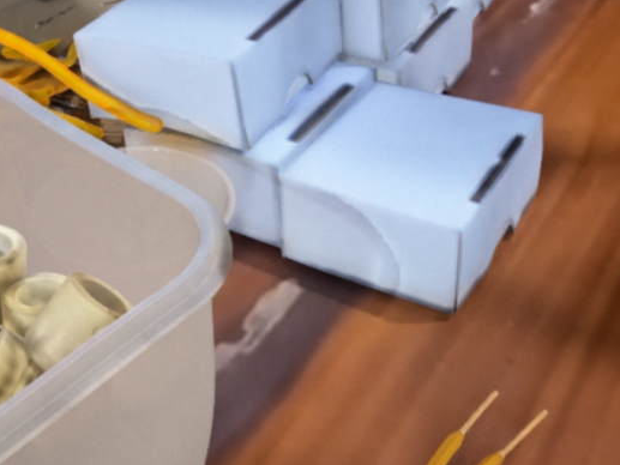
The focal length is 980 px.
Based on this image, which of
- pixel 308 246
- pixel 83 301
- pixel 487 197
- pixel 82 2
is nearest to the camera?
pixel 83 301

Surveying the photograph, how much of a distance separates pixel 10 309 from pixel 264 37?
120 millimetres

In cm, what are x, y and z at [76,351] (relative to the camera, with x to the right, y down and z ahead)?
(-4.3, 2.2, 18.2)

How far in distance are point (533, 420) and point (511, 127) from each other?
107 mm

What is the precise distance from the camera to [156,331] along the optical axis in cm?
19.4

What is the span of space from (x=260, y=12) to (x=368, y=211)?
0.262ft

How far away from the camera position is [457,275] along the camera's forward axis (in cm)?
29.8

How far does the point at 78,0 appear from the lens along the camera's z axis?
17.16 inches

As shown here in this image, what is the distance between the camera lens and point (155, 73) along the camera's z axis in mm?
318

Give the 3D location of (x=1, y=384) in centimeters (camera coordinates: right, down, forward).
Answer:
(-7.5, 3.7, 23.7)

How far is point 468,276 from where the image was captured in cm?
30.8

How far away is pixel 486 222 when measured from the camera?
0.307 metres

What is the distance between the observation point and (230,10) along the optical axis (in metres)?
0.330

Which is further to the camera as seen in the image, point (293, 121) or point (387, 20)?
point (387, 20)

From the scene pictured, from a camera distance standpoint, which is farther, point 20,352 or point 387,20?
point 387,20

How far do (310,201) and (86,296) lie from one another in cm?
9.6

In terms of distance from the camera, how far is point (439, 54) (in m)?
0.393
